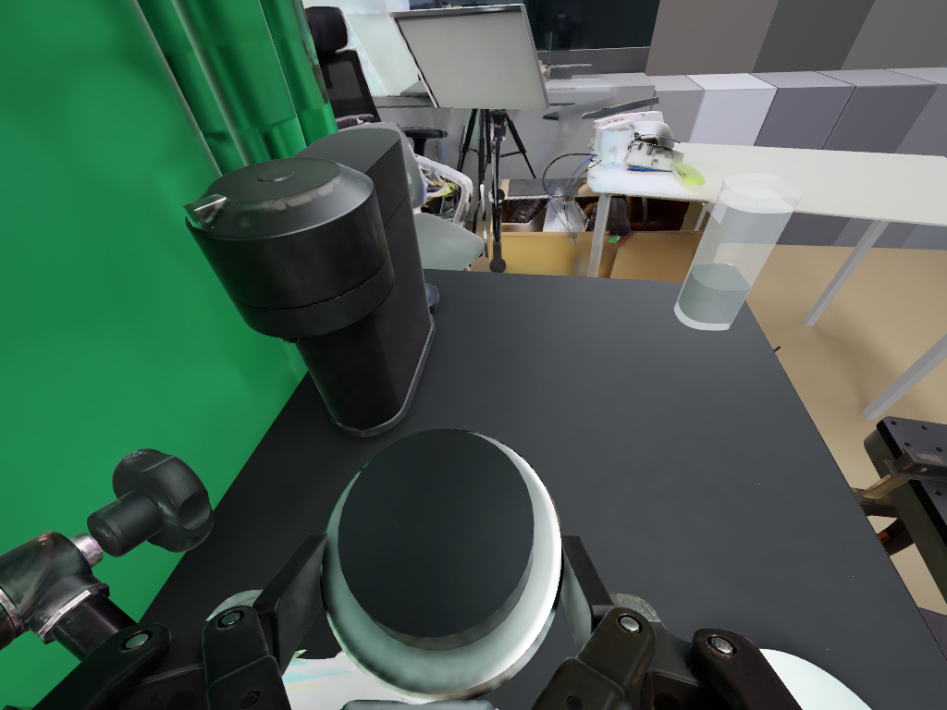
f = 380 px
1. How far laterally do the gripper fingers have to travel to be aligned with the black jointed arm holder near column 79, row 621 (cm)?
17.2cm left.
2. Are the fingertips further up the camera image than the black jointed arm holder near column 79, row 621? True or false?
True.
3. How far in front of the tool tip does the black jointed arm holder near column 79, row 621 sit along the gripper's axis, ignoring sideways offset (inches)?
0.8in.
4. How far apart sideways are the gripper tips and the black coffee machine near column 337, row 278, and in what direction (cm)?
9.9cm left.
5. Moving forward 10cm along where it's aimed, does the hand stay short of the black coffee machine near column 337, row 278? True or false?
True.
